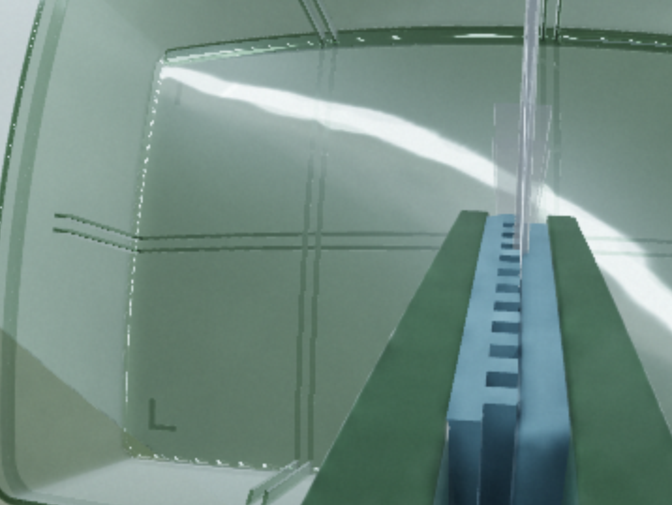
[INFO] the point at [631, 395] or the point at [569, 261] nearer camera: the point at [631, 395]
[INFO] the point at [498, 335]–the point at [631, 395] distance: 1 cm
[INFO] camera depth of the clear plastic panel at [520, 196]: 7 cm
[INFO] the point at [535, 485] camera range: 4 cm
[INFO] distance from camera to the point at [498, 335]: 5 cm
